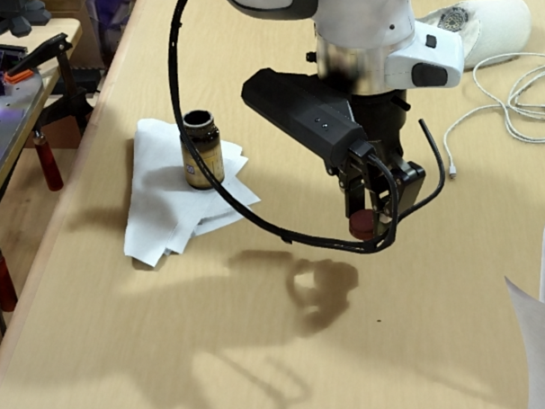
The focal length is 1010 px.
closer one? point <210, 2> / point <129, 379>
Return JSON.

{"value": "point <129, 379>"}

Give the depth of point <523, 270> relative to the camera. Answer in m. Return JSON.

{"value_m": 1.0}

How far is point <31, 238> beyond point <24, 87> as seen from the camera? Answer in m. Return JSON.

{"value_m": 1.0}

